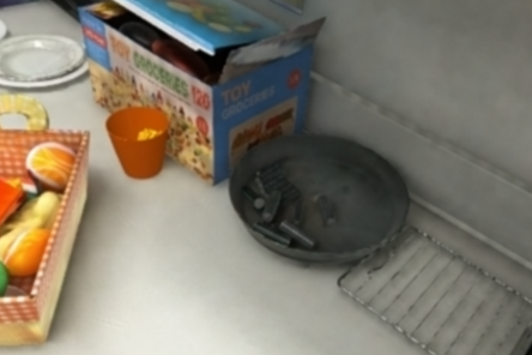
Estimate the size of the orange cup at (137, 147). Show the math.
Physical size ≈ 9.9 cm
Edges: (137, 107), (137, 178)
Apparent size = 178 - 107 = 71 px
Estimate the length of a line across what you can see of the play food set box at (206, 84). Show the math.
Physical size ≈ 33.6 cm
Edges: (86, 50), (305, 112)
Apparent size = √((305 - 86)² + (112 - 50)²) = 228 px
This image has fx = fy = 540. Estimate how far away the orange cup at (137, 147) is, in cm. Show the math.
Depth = focal length × physical size / apparent size = 540 × 9.9 / 71 = 75.3 cm
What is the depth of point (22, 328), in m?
0.517
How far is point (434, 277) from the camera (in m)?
0.696
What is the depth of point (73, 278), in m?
0.618
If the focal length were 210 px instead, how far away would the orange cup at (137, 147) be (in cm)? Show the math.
Depth = focal length × physical size / apparent size = 210 × 9.9 / 71 = 29.3 cm
